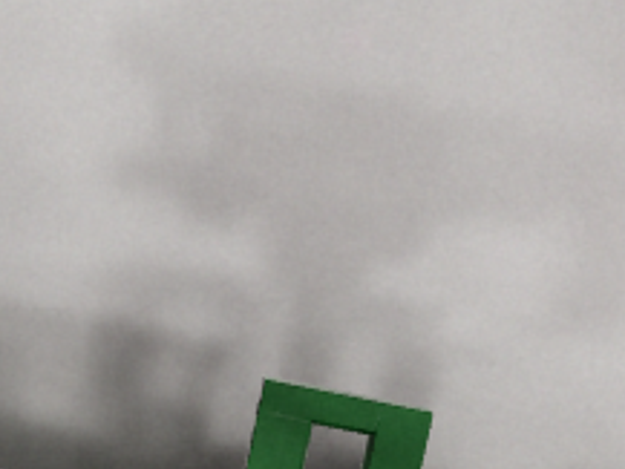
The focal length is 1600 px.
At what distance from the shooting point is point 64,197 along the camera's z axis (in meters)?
0.255

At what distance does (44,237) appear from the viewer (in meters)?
0.255

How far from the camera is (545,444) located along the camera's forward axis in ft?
0.862

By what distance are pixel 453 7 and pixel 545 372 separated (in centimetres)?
6.1

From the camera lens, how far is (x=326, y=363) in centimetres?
26.0

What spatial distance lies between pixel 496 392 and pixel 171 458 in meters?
0.054

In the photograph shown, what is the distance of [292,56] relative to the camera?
0.256 meters

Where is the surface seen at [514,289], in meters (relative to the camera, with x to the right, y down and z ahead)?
(0.032, 0.009, 0.261)

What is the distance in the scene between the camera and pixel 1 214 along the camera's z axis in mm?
255

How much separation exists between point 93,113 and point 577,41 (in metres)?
0.078

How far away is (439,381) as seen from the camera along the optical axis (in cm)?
26.1

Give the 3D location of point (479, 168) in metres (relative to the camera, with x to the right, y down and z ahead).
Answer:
(0.027, -0.011, 0.259)

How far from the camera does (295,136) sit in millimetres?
257

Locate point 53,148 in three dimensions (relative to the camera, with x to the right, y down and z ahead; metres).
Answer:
(-0.041, -0.014, 0.254)

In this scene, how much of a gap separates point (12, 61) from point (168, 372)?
56 millimetres

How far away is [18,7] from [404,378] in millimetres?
86

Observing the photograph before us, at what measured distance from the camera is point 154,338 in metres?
0.257
